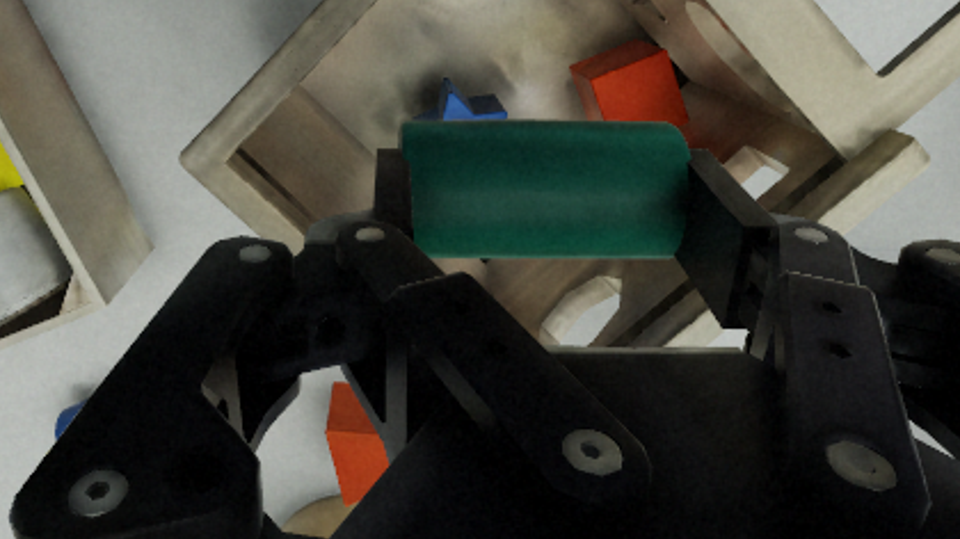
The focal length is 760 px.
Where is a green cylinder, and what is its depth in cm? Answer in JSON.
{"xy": [586, 179], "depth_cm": 15.6}
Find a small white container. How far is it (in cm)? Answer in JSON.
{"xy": [26, 272], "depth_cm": 29.8}
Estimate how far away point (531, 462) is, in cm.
7.5
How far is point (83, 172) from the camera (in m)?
0.316
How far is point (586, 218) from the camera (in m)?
0.157
